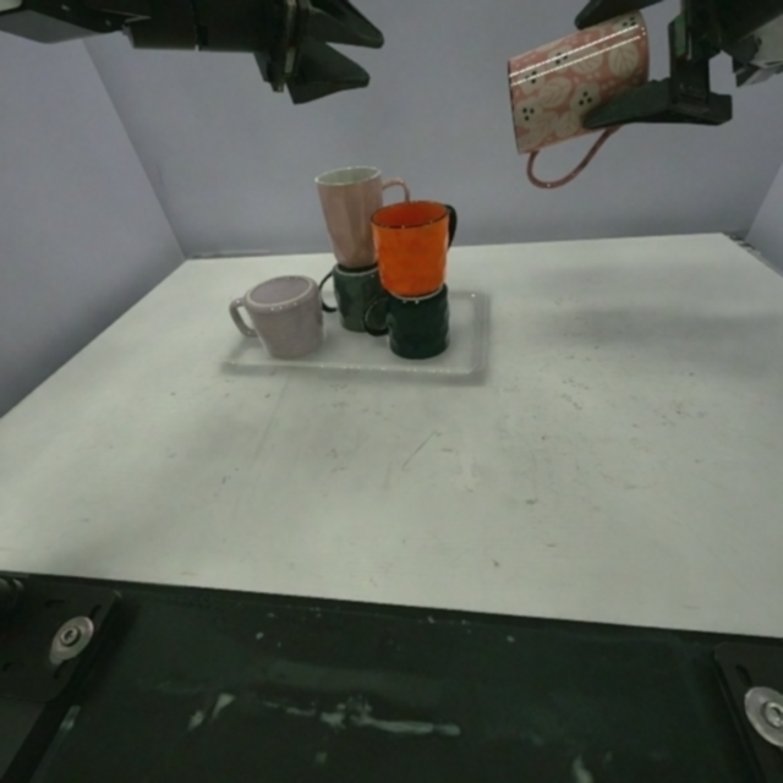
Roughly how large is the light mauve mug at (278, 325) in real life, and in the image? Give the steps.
True size ≈ 12.0 cm
Edge pixels: (269, 278), (285, 359)
Size in pixels = √((285 − 269)² + (359 − 278)²) = 83 px
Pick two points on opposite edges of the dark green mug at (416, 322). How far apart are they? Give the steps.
True size ≈ 12.4 cm
Edge pixels: (363, 328), (450, 319)
Size in pixels = √((450 − 363)² + (328 − 319)²) = 87 px
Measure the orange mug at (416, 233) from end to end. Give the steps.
True size ≈ 11.9 cm
Edge pixels: (411, 200), (426, 293)
Size in pixels = √((426 − 411)² + (293 − 200)²) = 94 px
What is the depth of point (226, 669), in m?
0.286
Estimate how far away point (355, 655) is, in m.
0.286
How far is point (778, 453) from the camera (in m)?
0.377
